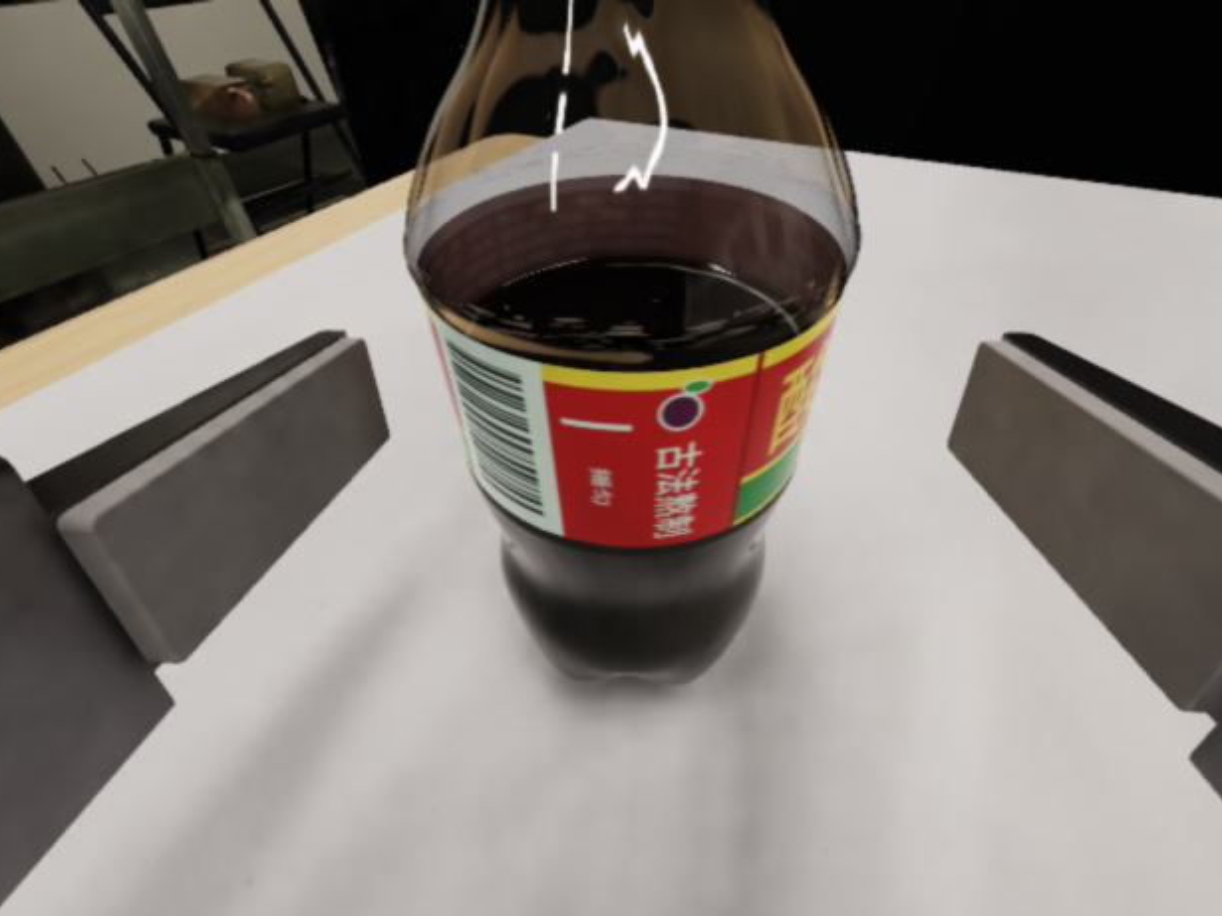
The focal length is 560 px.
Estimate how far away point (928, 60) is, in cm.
97.9
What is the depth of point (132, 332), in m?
0.291
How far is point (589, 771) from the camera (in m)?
0.122
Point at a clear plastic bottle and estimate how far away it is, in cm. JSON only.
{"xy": [712, 249], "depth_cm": 5.5}
